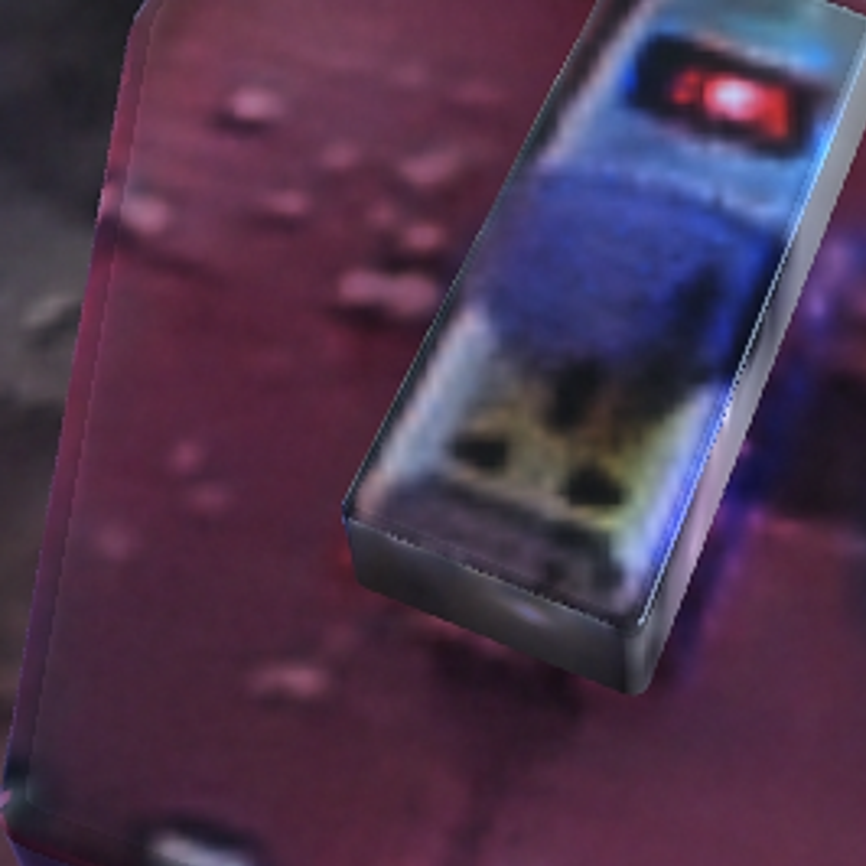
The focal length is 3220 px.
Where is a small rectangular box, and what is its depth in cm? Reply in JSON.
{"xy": [642, 203], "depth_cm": 54.0}
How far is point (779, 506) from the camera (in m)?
0.54
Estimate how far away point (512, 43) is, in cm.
58.7
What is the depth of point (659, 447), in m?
0.52
